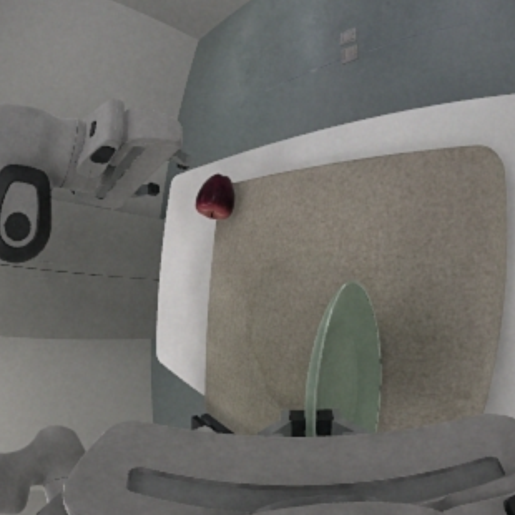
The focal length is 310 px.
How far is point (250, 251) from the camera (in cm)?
48.2
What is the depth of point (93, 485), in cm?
6.6
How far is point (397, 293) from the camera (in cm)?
31.4
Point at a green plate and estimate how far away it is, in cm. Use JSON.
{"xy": [351, 369], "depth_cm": 26.0}
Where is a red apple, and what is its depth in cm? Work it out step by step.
Location: (220, 188)
Endpoints: (209, 219), (223, 176)
Apparent span = sqrt((223 - 209)^2 + (219 - 176)^2) = 45 px
True span ≈ 7.7 cm
Distance from the camera = focal length * true span / apparent span = 310 * 7.7 / 45 = 53.0 cm
